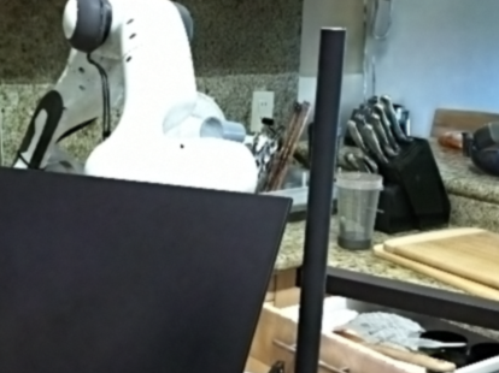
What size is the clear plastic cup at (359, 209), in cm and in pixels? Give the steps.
Physical size: about 17.8 cm
Opposite edges: (359, 172), (359, 250)
Apparent size = 250 - 172 = 78 px
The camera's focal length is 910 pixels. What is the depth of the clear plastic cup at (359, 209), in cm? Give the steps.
Distance from the camera = focal length * physical size / apparent size = 910 * 17.8 / 78 = 207.7 cm
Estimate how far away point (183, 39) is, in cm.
138.1
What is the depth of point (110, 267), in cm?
106.8
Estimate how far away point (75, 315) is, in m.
1.053
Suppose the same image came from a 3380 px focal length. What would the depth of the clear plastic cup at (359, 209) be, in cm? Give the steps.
Distance from the camera = focal length * physical size / apparent size = 3380 * 17.8 / 78 = 771.3 cm
